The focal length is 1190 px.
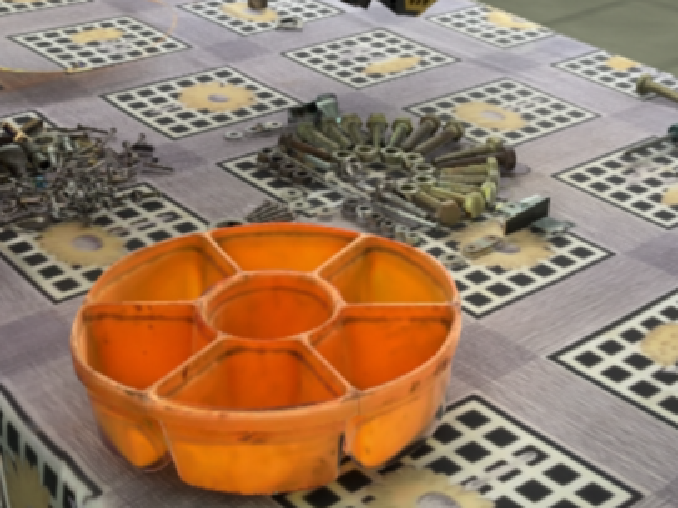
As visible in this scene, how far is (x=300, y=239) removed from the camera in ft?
2.350

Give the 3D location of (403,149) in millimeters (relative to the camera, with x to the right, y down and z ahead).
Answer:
(51, -83, 935)

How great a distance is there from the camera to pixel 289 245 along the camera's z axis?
71.8cm

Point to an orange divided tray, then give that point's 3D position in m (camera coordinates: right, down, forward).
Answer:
[219, 395], at (-0.059, 0.070, 0.599)

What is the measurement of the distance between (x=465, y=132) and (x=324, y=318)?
0.354 meters

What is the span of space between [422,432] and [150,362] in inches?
5.95

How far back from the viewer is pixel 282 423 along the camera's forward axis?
546 mm

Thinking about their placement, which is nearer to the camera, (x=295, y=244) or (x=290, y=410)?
(x=290, y=410)

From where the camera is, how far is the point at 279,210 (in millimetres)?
843

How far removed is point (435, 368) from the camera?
57.8cm

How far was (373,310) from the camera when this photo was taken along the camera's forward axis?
24.60 inches

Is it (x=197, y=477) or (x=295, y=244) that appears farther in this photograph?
(x=295, y=244)

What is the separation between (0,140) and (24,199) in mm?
104

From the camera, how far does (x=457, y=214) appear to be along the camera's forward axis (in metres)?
0.828

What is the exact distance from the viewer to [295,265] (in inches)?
28.40

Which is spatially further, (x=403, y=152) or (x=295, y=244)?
(x=403, y=152)

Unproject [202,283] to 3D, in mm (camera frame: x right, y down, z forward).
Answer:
(-80, 17, 709)

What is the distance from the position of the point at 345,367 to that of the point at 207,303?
0.267ft
